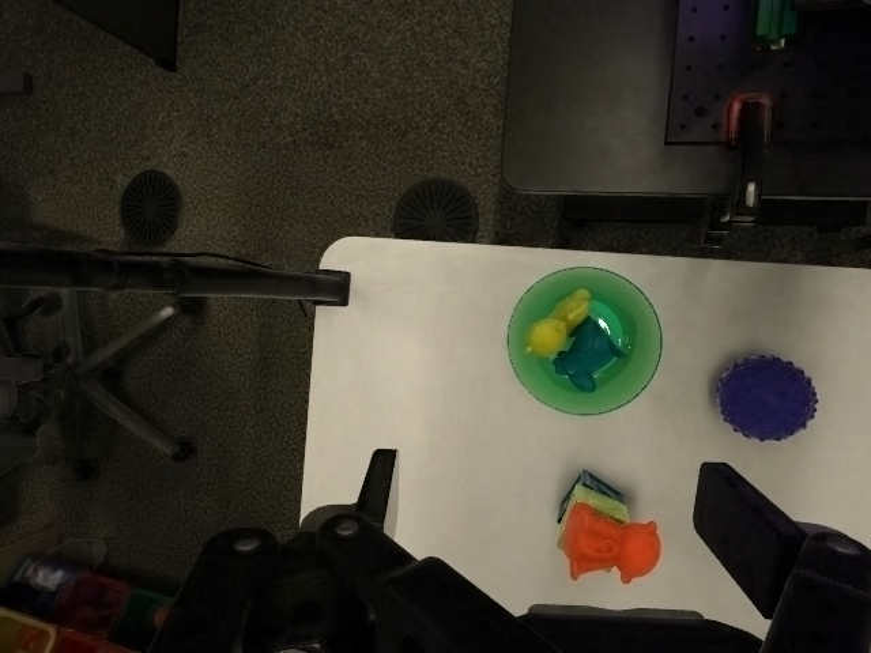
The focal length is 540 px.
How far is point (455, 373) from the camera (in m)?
0.661
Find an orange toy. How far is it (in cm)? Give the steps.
Pixel: (589, 536)
Edges: (563, 540), (661, 545)
Size in pixels = √((661 - 563)² + (545 - 540)²) = 98 px
Actual size ≈ 8.5 cm
Depth = focal length · actual size / size in pixels = 540 · 8.5 / 98 = 46.8 cm
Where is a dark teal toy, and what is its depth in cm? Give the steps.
Pixel: (572, 363)
Edges: (567, 377), (609, 333)
Size in pixels = √((609 - 567)² + (377 - 333)²) = 61 px
Actual size ≈ 6.5 cm
Depth = focal length · actual size / size in pixels = 540 · 6.5 / 61 = 57.5 cm
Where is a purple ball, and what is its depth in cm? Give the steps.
Pixel: (751, 404)
Edges: (754, 355), (778, 440)
Size in pixels = √((778 - 754)² + (440 - 355)²) = 88 px
Actual size ≈ 8.4 cm
Depth = focal length · actual size / size in pixels = 540 · 8.4 / 88 = 51.5 cm
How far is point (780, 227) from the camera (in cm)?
111.5
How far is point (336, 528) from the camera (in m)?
0.107
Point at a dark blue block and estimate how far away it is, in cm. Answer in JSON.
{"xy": [606, 490], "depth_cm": 59.0}
